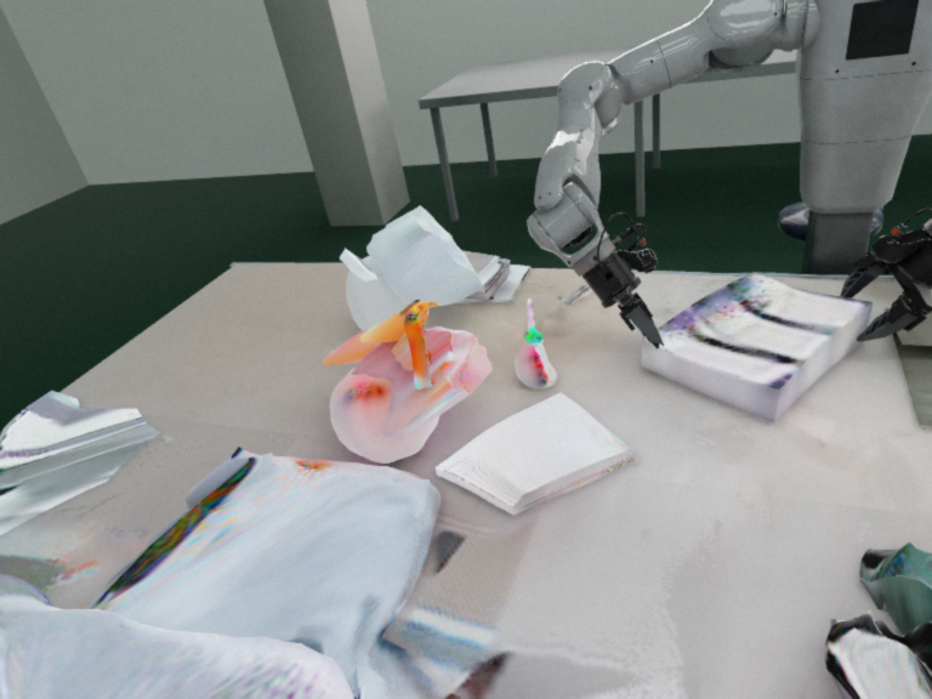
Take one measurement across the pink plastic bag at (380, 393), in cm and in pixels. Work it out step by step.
Actual span ≈ 23.1 cm
Opposite edges: (339, 439), (442, 327)
Span in pixels = √((442 - 339)² + (439 - 327)²) = 152 px
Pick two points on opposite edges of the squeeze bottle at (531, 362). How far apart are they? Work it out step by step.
Actual span ≈ 8.4 cm
Opposite edges: (521, 343), (544, 388)
Span in pixels = √((544 - 521)² + (388 - 343)²) = 51 px
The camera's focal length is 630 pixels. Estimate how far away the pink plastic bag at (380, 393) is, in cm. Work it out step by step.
Depth = focal length · actual span / span in pixels = 630 · 23.1 / 152 = 95.7 cm
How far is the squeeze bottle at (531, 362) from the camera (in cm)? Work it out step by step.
Depth = focal length · actual span / span in pixels = 630 · 8.4 / 51 = 103.8 cm
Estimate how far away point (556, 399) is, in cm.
100.3
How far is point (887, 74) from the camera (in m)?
1.03
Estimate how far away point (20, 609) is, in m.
0.44
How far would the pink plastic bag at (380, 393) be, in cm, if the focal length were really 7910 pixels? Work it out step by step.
Depth = focal length · actual span / span in pixels = 7910 · 23.1 / 152 = 1202.1 cm
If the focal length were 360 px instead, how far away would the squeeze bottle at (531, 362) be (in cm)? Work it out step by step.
Depth = focal length · actual span / span in pixels = 360 · 8.4 / 51 = 59.3 cm
